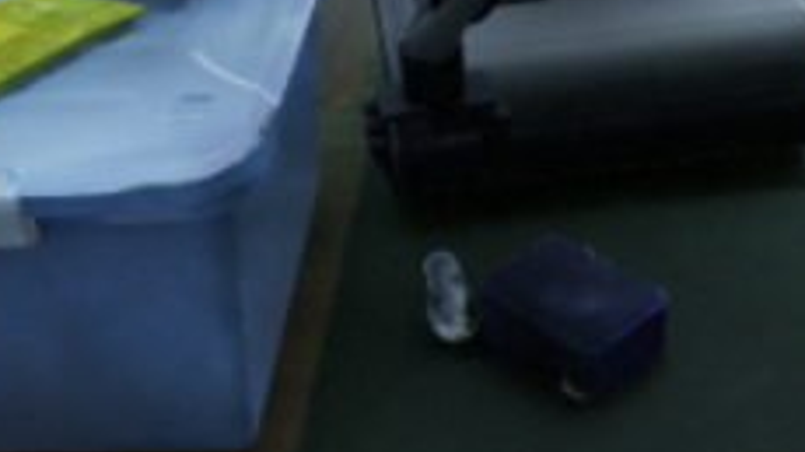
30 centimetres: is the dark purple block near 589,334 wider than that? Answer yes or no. no
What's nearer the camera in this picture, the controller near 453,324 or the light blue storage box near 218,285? light blue storage box
